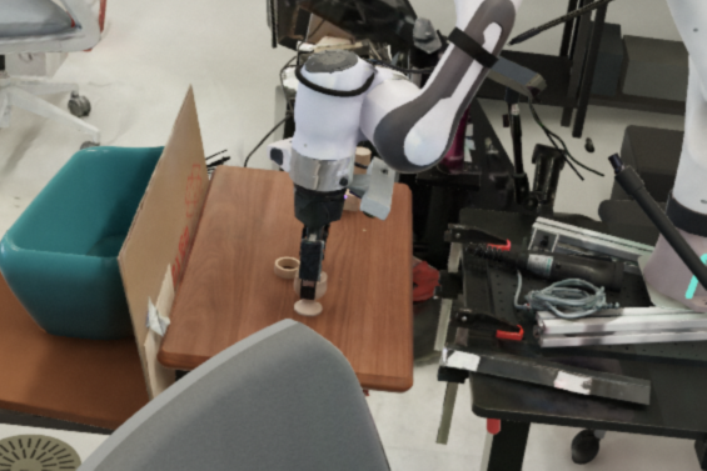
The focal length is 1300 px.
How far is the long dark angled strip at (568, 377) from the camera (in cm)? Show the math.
Physical size ≈ 29.0 cm
Endpoints: (443, 354), (650, 393)
Apparent size = √((650 − 443)² + (393 − 354)²) = 211 px
Depth = focal length × physical size / apparent size = 1300 × 29.0 / 211 = 178.7 cm
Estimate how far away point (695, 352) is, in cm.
190.4
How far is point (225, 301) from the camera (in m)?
1.891
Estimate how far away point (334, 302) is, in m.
1.912
